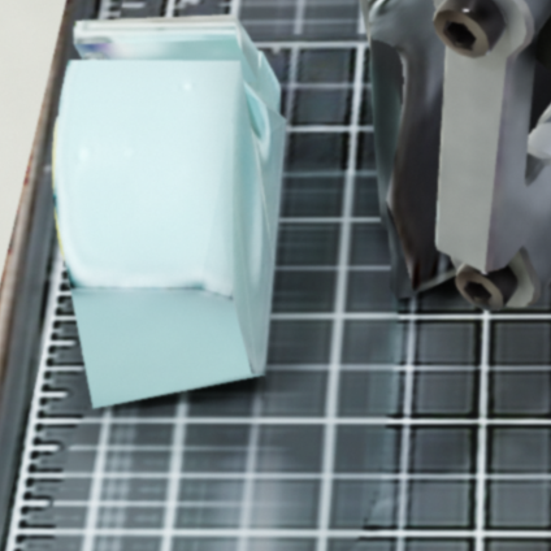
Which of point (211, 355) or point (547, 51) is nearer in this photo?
point (547, 51)

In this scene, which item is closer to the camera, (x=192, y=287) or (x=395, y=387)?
(x=192, y=287)

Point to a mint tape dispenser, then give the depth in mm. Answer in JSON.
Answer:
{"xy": [215, 144], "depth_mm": 502}

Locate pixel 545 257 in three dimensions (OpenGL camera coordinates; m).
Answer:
(0.025, 0.002, -0.298)

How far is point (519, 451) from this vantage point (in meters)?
0.52

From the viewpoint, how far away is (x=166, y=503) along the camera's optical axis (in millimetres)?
516

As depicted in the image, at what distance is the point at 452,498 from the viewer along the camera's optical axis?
513 millimetres

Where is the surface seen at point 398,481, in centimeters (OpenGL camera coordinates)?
(2.0, -3.4, -51.6)

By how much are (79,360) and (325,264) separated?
4.7cm

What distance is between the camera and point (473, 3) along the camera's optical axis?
0.844 feet

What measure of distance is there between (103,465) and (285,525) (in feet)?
0.11

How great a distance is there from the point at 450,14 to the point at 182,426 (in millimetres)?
277

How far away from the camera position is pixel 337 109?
0.59 meters

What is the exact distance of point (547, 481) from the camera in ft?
1.69

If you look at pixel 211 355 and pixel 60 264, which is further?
pixel 60 264

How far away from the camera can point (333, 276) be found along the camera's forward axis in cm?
55.4

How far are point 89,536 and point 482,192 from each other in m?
0.24

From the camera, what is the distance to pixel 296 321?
546mm
